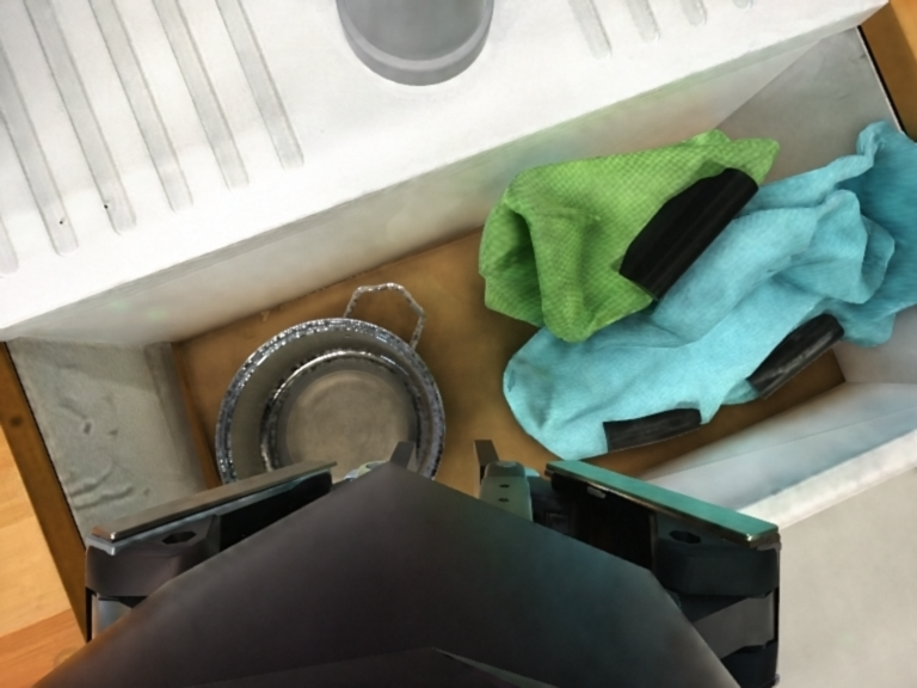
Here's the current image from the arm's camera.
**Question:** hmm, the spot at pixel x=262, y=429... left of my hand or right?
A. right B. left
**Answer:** B. left

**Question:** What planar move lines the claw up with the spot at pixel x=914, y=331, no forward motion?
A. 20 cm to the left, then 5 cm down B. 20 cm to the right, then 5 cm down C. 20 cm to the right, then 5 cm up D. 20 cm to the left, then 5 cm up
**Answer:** C. 20 cm to the right, then 5 cm up

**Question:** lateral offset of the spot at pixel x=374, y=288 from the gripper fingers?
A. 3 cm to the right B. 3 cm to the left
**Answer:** B. 3 cm to the left

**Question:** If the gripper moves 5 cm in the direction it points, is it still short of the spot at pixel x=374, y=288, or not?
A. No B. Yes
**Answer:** A. No

